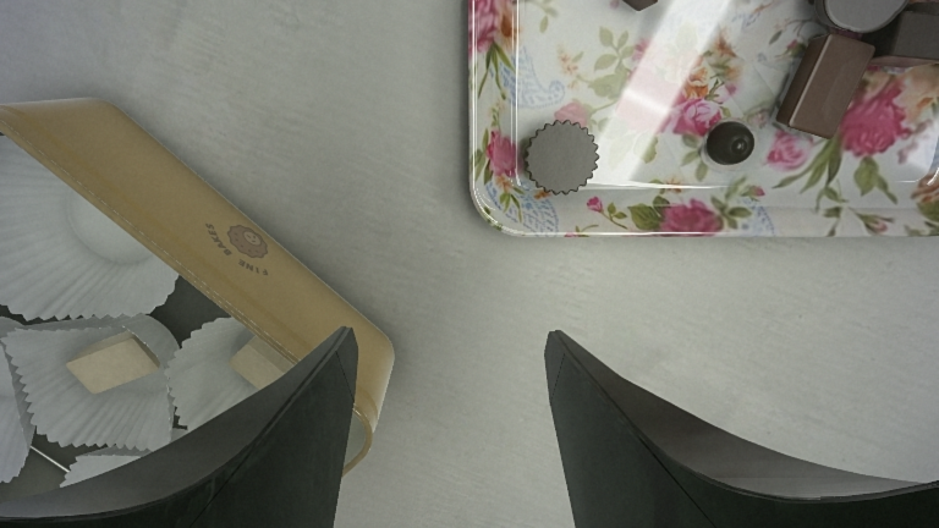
How far to go forward till I'm level with the dark round chocolate at (563, 169), in mm? 91 mm
In the approach direction, what's the distance between the fingertips and the brown bar chocolate at (835, 59), in mm? 107 mm
What is the Euclidean distance from the gripper fingertips to the tiny dark chocolate at (736, 142), in mm? 148 mm
How far are the tips of the gripper jaws from the cream bar chocolate at (125, 357), in mm? 182 mm
How far must the fingertips go to be at the spot at (76, 185), in mm? 130 mm
Distance the end effector must still advance to draw even with the spot at (713, 89), in mm? 115 mm
